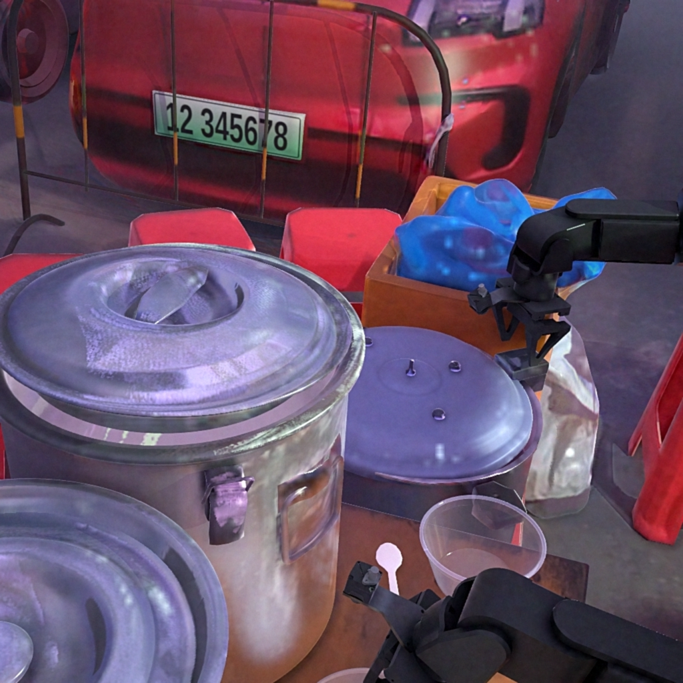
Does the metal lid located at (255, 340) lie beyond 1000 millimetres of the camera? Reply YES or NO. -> NO
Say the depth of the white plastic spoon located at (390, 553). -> 1118 millimetres
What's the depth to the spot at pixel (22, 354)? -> 752 millimetres
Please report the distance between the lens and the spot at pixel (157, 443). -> 1129 millimetres
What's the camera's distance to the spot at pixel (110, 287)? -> 837 millimetres
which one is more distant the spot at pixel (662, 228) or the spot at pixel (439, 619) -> the spot at pixel (662, 228)
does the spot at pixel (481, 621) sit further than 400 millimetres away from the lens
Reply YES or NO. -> YES
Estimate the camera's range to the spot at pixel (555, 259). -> 1301 millimetres
